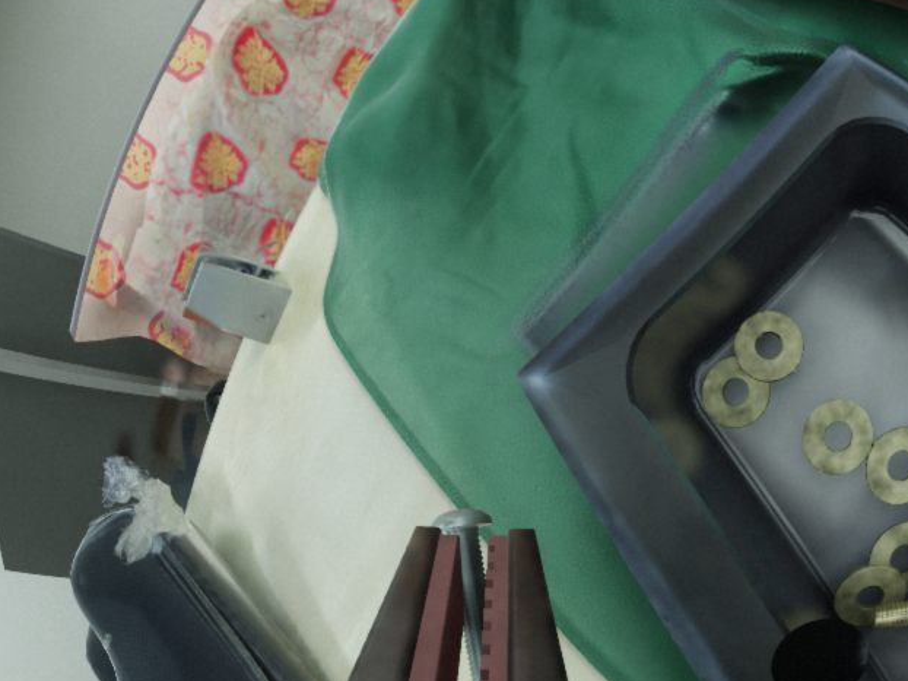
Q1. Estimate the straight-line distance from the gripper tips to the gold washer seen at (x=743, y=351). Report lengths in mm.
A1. 79 millimeters in a straight line.

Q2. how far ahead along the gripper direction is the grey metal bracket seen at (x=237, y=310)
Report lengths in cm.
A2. Around 19.0 centimeters forward.

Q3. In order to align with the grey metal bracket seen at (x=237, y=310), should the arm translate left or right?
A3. The grey metal bracket seen at (x=237, y=310)? left.

